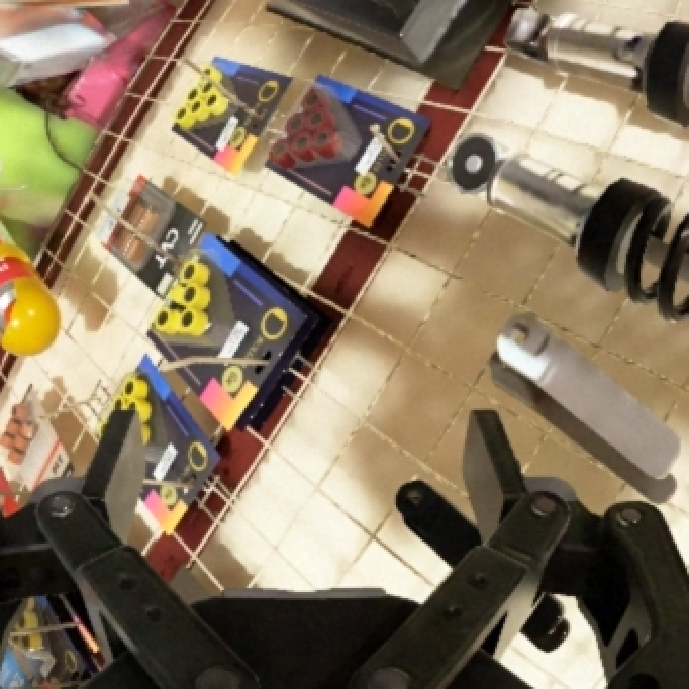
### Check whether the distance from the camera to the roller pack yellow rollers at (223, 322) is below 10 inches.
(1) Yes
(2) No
2

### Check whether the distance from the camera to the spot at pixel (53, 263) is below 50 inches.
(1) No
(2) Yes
2

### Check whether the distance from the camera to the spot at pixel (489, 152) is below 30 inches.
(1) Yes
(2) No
1

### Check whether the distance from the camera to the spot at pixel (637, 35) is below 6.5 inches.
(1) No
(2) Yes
1

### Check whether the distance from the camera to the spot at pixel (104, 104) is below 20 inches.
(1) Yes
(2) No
2

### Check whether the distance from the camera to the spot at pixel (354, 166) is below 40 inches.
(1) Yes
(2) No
1

